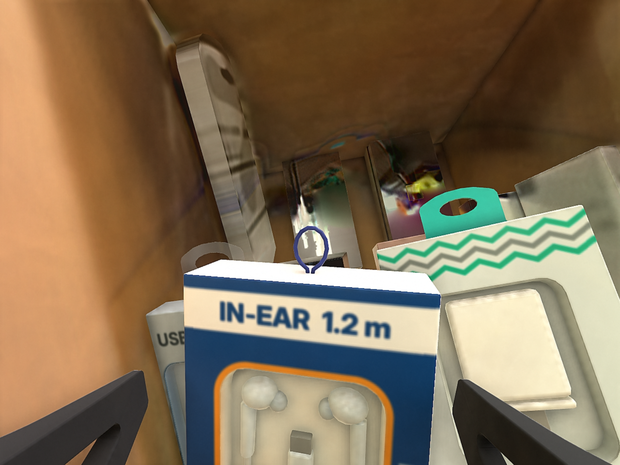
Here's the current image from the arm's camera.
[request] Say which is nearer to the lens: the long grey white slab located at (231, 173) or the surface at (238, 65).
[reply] The long grey white slab located at (231, 173).
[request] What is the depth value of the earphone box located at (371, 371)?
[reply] I'd estimate 4.1 inches.
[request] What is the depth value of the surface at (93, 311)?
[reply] 4.8 inches or so.
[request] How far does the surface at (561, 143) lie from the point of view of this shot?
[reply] Depth: 11.2 inches.
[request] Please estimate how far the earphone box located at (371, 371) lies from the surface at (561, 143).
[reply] Straight line: 11.8 inches.
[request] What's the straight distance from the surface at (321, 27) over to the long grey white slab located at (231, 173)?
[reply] I get 6.1 inches.
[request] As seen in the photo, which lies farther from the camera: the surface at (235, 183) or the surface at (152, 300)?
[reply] The surface at (235, 183), I'd say.
